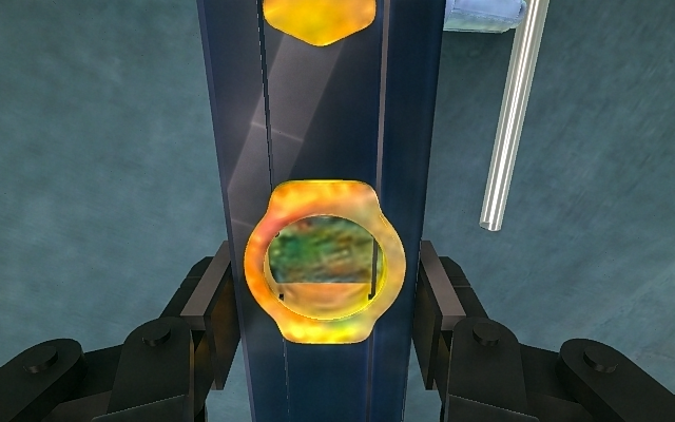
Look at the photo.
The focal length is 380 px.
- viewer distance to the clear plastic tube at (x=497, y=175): 18.4cm.
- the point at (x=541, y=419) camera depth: 6.9cm.
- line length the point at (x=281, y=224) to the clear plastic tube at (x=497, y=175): 13.4cm.
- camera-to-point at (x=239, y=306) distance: 10.0cm.
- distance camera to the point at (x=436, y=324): 8.1cm.
